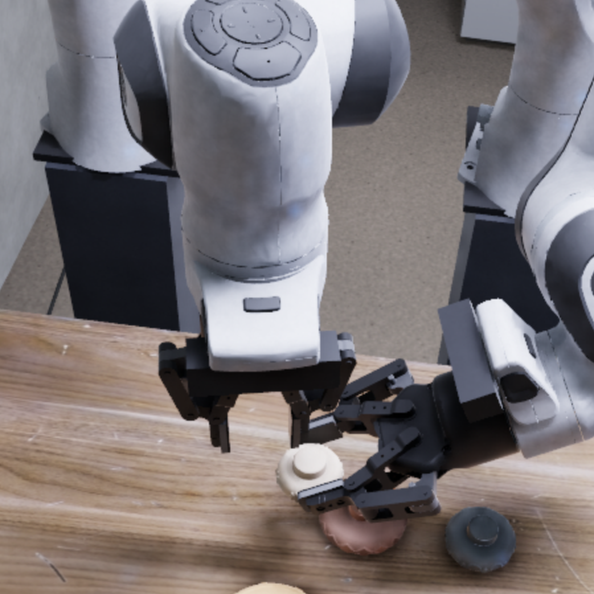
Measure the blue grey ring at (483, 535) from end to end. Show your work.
True size ~ 6.1 cm
Edges: (455, 514), (505, 564)
Size in the image = sqrt((505 - 455)**2 + (564 - 514)**2) = 71 px
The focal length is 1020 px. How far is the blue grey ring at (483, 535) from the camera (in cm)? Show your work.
Depth = focal length * true size / size in the image = 1020 * 6.1 / 71 = 87.6 cm
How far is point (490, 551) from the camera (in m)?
0.859
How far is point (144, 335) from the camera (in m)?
1.007
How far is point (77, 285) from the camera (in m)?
1.304
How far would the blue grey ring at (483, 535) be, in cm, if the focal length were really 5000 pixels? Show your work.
Depth = focal length * true size / size in the image = 5000 * 6.1 / 71 = 429.6 cm
